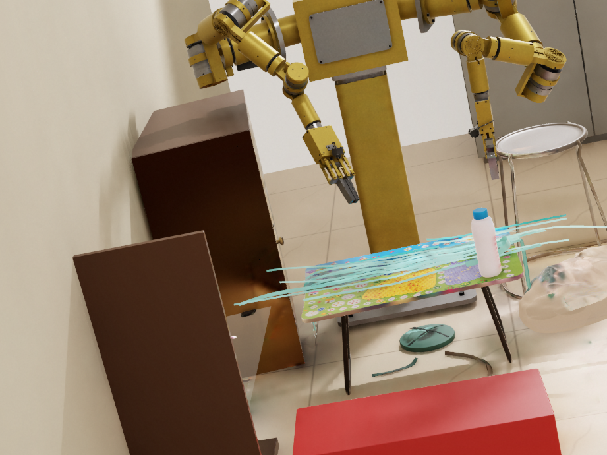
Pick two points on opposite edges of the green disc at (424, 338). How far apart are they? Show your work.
Physical size ≈ 16.7 cm
Edge pixels: (400, 343), (455, 333)
Apparent size = √((455 - 400)² + (343 - 333)²) = 56 px
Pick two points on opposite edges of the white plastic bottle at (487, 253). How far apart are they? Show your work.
Physical size ≈ 16.5 cm
Edge pixels: (481, 219), (491, 276)
Apparent size = √((491 - 481)² + (276 - 219)²) = 58 px
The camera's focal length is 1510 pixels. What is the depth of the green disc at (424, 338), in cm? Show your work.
Distance = focal length · physical size / apparent size = 1510 · 16.7 / 56 = 450.3 cm
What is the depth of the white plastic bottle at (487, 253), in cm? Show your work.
Distance = focal length · physical size / apparent size = 1510 · 16.5 / 58 = 429.6 cm
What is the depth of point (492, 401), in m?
3.742
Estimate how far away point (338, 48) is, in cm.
457.9
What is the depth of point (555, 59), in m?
4.266
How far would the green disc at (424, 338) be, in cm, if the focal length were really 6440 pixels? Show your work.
Distance = focal length · physical size / apparent size = 6440 · 16.7 / 56 = 1920.5 cm
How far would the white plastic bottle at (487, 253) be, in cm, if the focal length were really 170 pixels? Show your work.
Distance = focal length · physical size / apparent size = 170 · 16.5 / 58 = 48.4 cm
